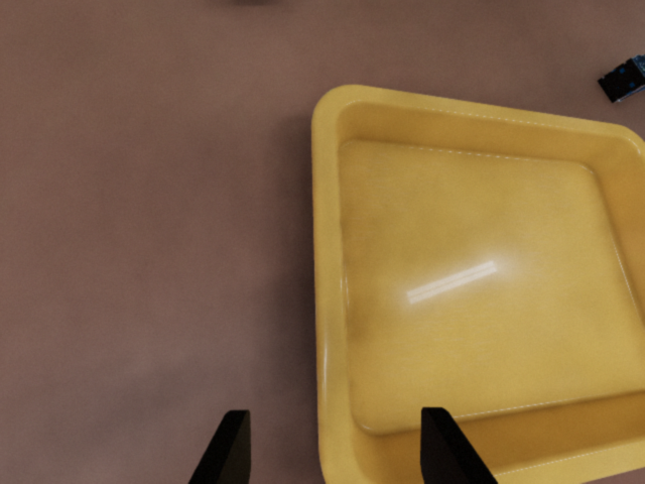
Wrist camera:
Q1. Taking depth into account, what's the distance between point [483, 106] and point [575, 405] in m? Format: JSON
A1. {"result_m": 0.243}

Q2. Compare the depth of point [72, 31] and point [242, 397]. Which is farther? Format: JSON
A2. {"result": "point [72, 31]"}

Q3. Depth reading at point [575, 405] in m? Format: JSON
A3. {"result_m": 0.167}

